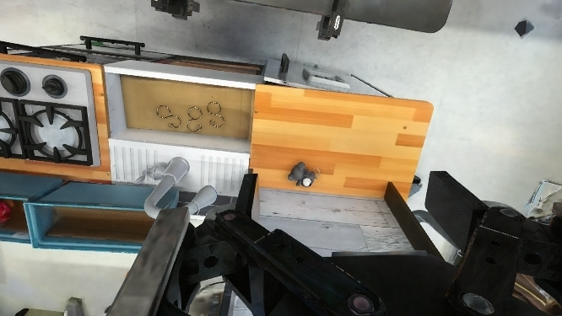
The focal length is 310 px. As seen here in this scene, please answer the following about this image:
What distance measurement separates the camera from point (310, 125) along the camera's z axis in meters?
0.688

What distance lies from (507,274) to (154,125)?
0.812 meters

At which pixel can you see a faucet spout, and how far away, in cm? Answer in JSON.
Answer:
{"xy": [152, 208], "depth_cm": 53.0}

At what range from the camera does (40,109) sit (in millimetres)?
654

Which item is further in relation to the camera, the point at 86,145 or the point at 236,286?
the point at 86,145

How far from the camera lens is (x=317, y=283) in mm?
76

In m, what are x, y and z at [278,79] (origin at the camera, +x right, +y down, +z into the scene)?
(-0.006, -0.171, 0.662)

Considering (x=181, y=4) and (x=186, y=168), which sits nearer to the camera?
(x=181, y=4)

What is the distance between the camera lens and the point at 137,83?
727 millimetres

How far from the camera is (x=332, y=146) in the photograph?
2.322 ft

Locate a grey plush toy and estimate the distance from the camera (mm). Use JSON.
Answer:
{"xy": [303, 173], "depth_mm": 708}

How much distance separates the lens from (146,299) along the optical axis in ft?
0.237

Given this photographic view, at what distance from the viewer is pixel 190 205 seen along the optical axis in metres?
0.546

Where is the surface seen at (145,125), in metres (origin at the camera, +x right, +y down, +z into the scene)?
(-0.350, -0.085, 0.784)

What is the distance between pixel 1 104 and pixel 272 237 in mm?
815

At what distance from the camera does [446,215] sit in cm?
13.8

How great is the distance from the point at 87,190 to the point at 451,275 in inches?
28.17

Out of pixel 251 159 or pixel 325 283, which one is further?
pixel 251 159

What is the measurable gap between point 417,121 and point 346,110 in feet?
0.537
